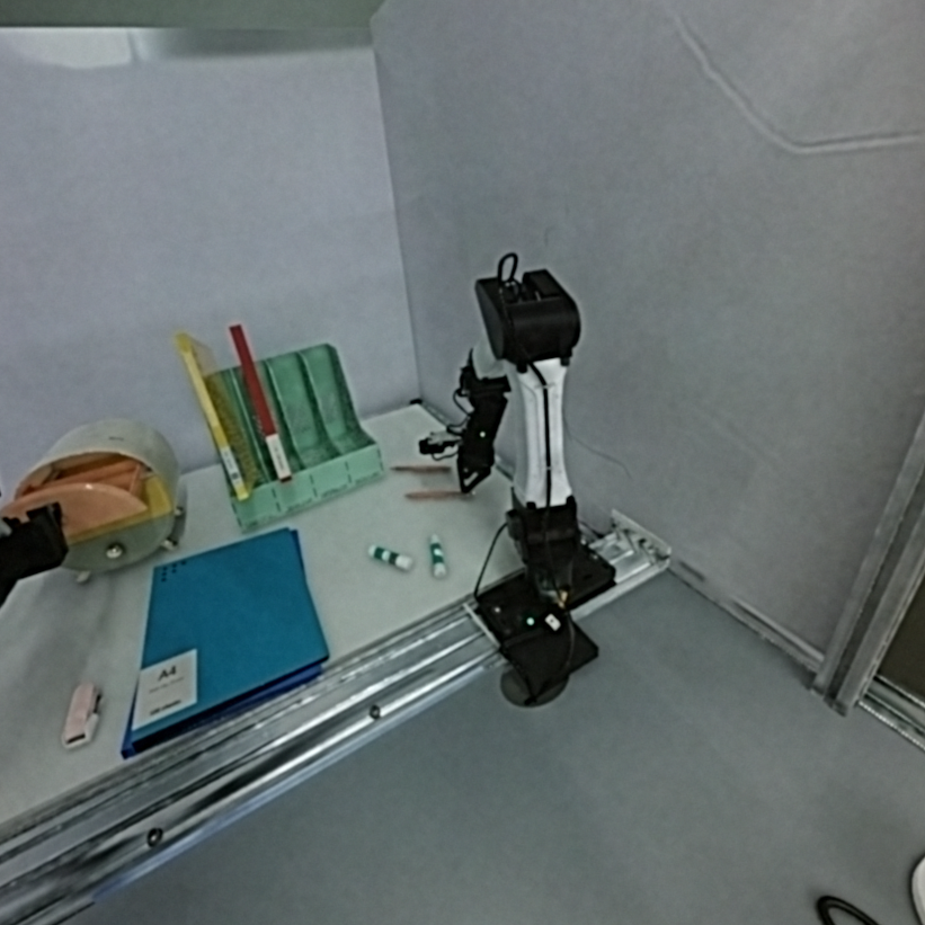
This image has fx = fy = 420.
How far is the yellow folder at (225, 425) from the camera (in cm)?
79.0
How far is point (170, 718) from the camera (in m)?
0.503
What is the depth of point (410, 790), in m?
0.431
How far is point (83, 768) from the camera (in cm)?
49.7
